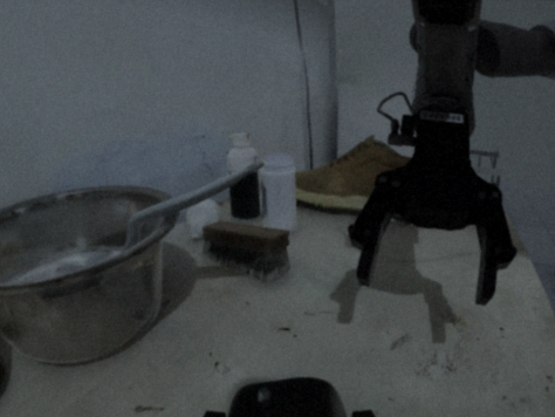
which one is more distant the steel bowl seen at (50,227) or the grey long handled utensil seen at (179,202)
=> The steel bowl.
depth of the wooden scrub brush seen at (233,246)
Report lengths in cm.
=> 34.3 cm.
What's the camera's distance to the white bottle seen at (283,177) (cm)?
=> 41.9 cm.
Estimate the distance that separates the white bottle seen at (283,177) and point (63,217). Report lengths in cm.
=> 27.3 cm.
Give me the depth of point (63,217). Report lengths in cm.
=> 30.7 cm.
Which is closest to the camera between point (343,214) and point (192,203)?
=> Point (192,203).
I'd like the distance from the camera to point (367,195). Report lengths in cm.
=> 48.2 cm.
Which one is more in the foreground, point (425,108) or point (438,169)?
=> Point (438,169).
